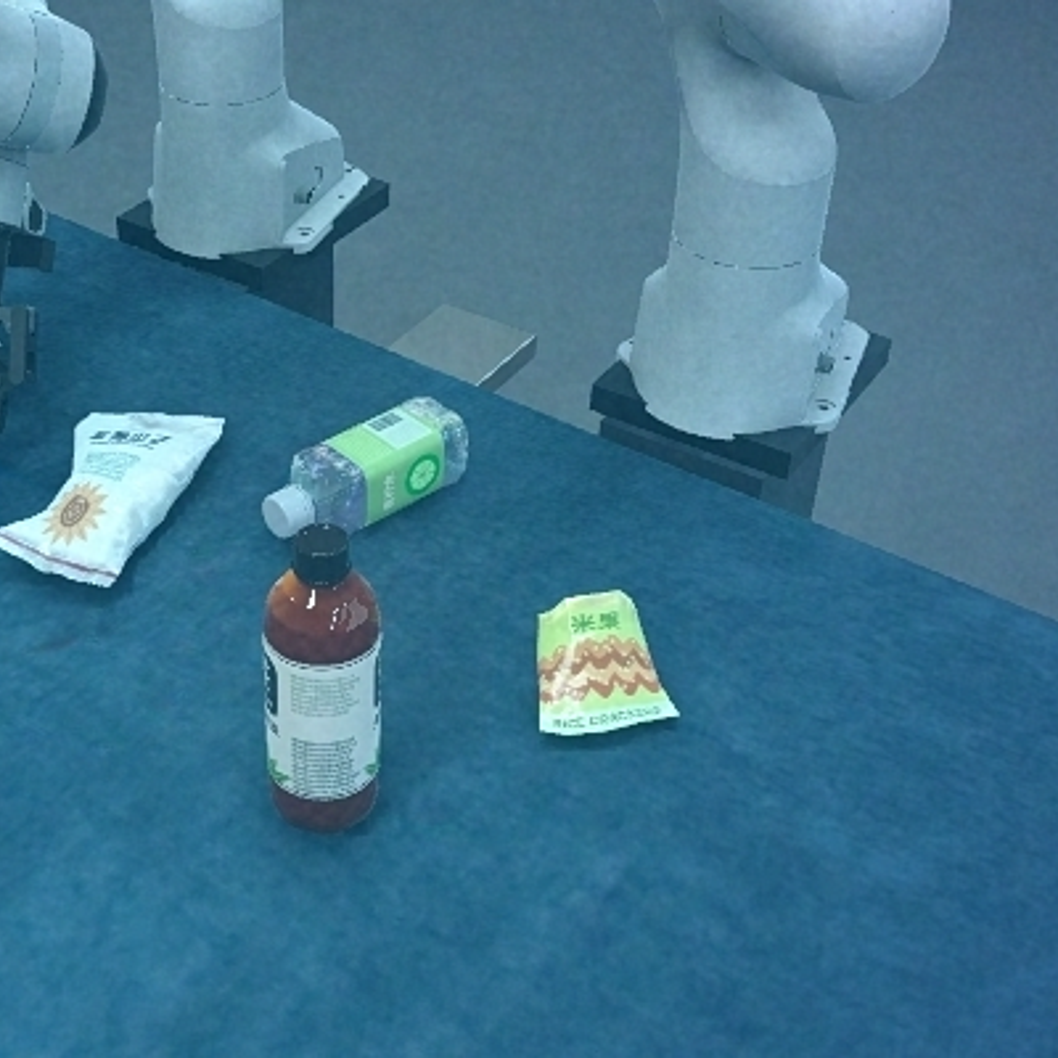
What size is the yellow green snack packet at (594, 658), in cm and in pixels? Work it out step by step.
Real size ≈ 9.0 cm
Endpoints: (581, 595), (610, 729)
Apparent size = √((610 − 581)² + (729 − 595)²) = 137 px
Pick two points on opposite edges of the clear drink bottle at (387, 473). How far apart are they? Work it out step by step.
Real size ≈ 6.9 cm
Endpoints: (363, 423), (404, 507)
Apparent size = √((404 − 363)² + (507 − 423)²) = 93 px
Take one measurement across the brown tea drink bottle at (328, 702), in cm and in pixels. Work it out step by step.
Real size ≈ 6.6 cm
Endpoints: (265, 702), (380, 702)
Apparent size = 380 − 265 = 115 px
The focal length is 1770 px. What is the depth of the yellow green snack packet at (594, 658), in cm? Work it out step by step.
Distance = focal length × real size / apparent size = 1770 × 9.0 / 137 = 116.3 cm
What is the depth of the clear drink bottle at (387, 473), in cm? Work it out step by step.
Distance = focal length × real size / apparent size = 1770 × 6.9 / 93 = 131.3 cm
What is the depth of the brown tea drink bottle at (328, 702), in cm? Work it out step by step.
Distance = focal length × real size / apparent size = 1770 × 6.6 / 115 = 101.6 cm
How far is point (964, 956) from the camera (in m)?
0.98
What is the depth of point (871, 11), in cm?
110.5
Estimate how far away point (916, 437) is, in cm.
269.1
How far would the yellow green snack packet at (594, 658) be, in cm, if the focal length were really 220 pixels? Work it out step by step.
Distance = focal length × real size / apparent size = 220 × 9.0 / 137 = 14.5 cm
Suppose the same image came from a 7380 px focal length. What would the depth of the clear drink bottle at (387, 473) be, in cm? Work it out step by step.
Distance = focal length × real size / apparent size = 7380 × 6.9 / 93 = 547.5 cm
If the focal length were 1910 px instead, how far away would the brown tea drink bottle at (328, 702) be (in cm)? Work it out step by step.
Distance = focal length × real size / apparent size = 1910 × 6.6 / 115 = 109.6 cm
